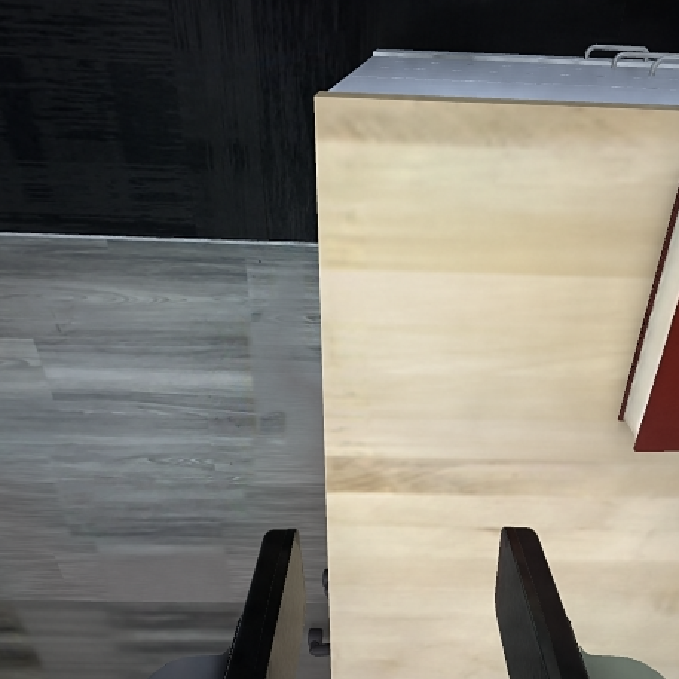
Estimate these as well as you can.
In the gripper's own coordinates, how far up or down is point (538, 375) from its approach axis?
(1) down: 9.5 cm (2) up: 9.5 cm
(1)
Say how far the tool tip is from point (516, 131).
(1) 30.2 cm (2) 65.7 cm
(1)
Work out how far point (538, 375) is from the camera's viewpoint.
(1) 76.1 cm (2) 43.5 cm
(2)
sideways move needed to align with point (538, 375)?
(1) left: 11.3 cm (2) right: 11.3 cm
(2)
